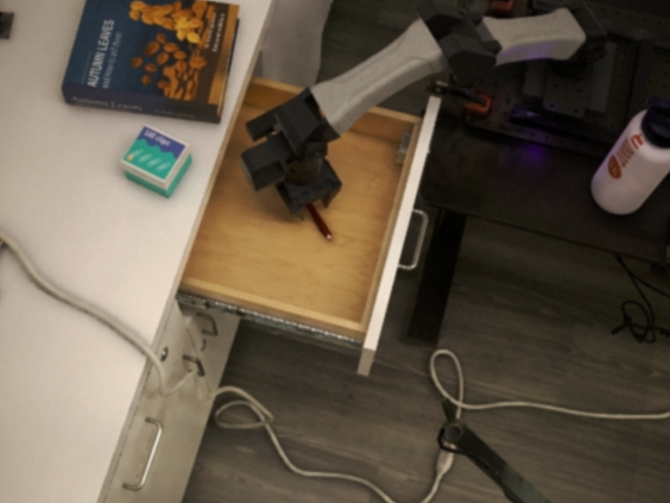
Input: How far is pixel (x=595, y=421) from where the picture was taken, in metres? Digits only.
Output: 2.20
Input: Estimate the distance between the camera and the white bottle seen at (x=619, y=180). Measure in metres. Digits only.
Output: 1.47
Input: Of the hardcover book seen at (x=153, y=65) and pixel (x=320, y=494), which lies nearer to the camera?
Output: hardcover book seen at (x=153, y=65)
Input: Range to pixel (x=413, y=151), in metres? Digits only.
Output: 1.54
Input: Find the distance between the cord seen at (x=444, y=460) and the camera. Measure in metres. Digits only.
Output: 2.13
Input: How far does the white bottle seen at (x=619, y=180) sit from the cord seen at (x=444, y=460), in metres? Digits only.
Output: 0.89
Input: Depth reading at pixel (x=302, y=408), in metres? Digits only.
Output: 2.18
